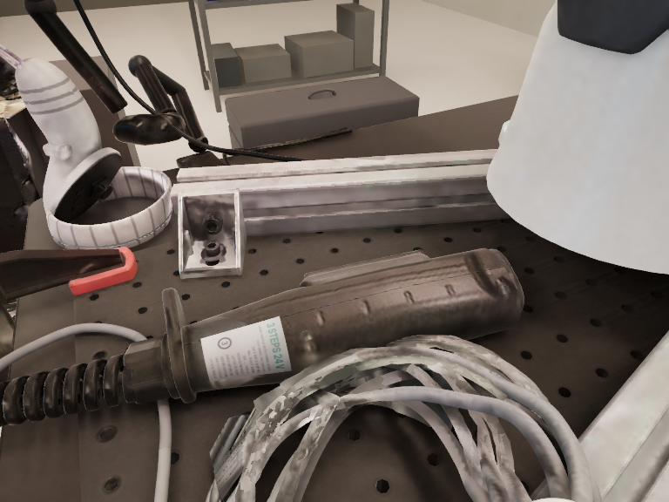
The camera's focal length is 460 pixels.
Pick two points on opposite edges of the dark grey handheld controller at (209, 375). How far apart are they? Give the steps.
Physical size ≈ 21.4 cm
Edge pixels: (27, 375), (525, 375)
Apparent size = 525 - 27 = 498 px
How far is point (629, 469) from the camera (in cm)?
16.6
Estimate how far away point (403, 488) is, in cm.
18.9
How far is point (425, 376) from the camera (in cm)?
18.2
